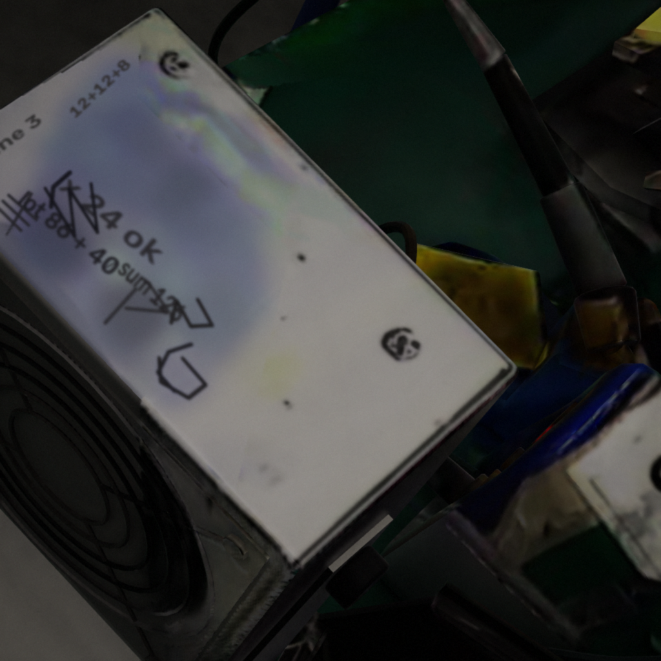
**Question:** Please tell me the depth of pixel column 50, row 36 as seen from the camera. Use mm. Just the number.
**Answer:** 1903

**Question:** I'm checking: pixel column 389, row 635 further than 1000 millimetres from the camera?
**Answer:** no

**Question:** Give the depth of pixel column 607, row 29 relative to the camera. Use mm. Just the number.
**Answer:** 1013

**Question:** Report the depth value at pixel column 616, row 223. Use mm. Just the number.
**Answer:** 930

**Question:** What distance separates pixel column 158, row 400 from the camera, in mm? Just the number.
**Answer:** 468

